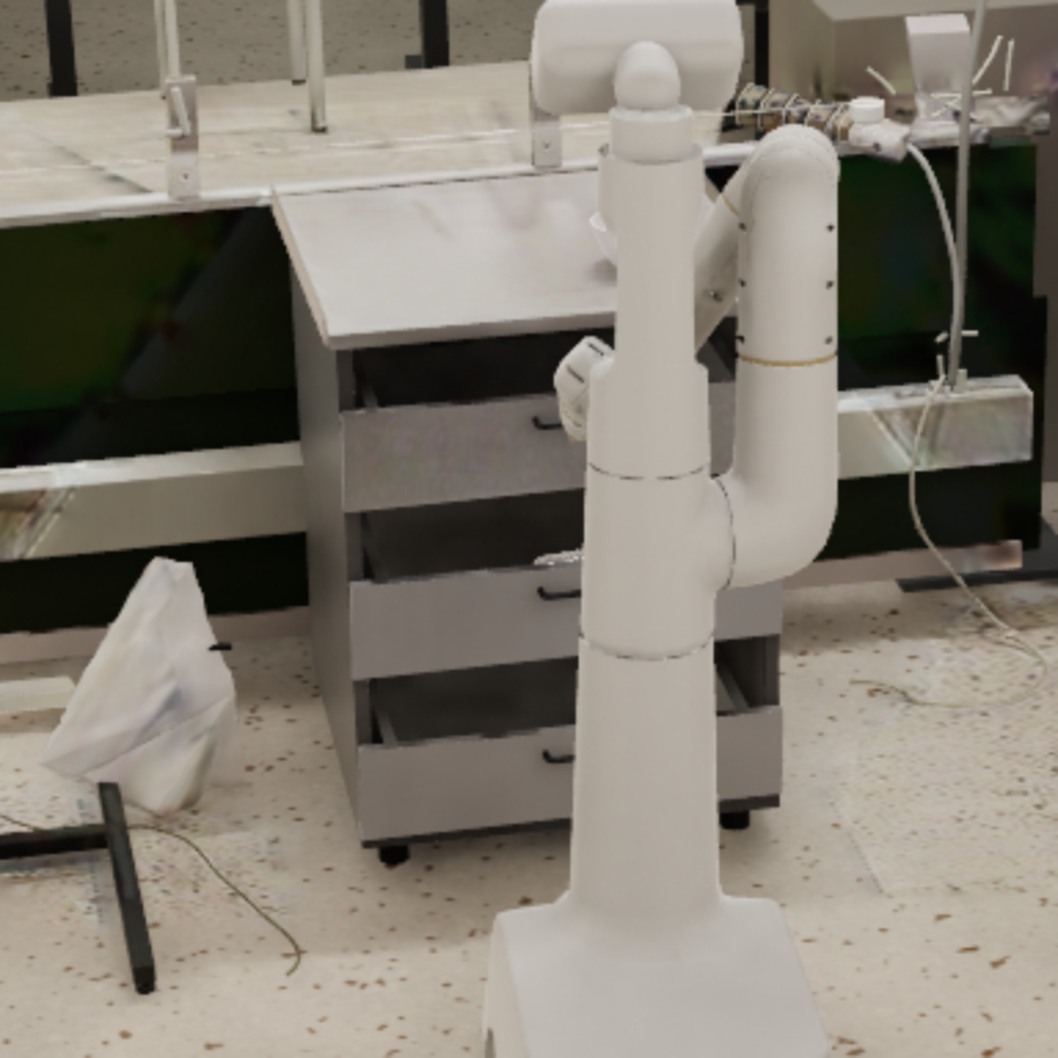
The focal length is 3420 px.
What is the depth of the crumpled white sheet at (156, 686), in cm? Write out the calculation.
Physical size ≈ 23.2 cm
Edge pixels: (96, 654), (239, 731)
Size in pixels = √((239 - 96)² + (731 - 654)²) = 162 px
Distance from the camera = focal length × physical size / size in pixels = 3420 × 23.2 / 162 = 489.8 cm
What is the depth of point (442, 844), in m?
4.807
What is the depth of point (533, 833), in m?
4.824
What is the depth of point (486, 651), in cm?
458.6
